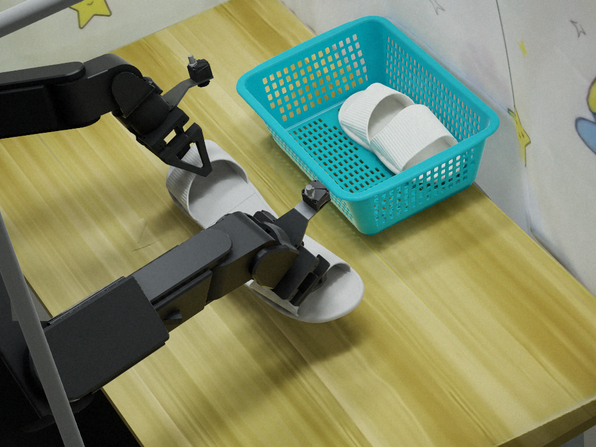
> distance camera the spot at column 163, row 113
~2.2 m
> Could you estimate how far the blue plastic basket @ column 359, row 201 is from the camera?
~2.2 m
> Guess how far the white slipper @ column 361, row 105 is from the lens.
~2.4 m
